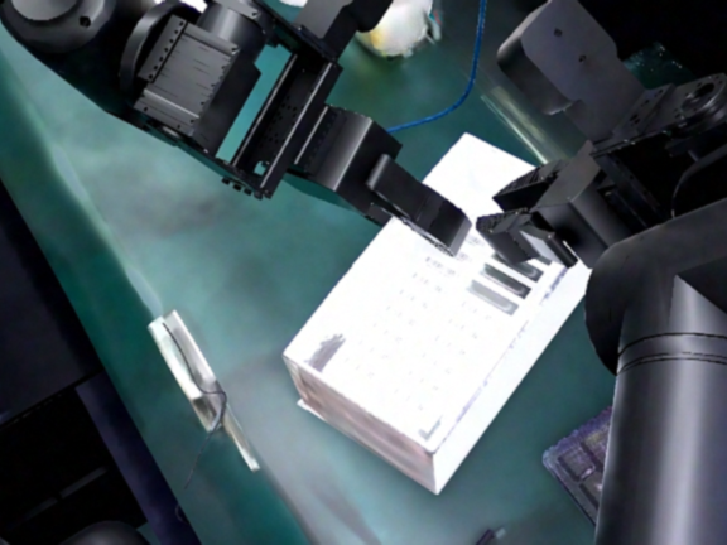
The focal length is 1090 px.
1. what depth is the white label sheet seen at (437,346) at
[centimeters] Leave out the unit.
76.2
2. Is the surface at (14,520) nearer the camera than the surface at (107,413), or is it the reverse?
surface at (107,413)
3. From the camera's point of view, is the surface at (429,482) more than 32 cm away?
yes
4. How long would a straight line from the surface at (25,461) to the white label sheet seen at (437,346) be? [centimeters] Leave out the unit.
65.2
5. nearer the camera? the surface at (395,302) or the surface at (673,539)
surface at (673,539)
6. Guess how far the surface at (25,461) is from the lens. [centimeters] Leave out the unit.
122.5
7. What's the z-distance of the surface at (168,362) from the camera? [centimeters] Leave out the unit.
83.9
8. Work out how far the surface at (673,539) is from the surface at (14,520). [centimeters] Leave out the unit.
105.9
